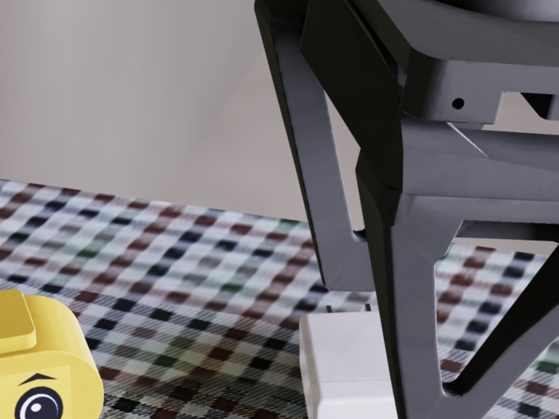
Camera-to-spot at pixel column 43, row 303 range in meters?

About 0.59 metres.

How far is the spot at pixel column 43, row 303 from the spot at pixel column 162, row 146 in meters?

About 1.61 metres.

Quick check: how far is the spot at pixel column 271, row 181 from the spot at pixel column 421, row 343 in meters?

About 1.84 metres.

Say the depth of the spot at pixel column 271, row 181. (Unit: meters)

About 2.24 metres.

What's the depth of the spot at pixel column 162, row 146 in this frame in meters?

About 2.19 metres.

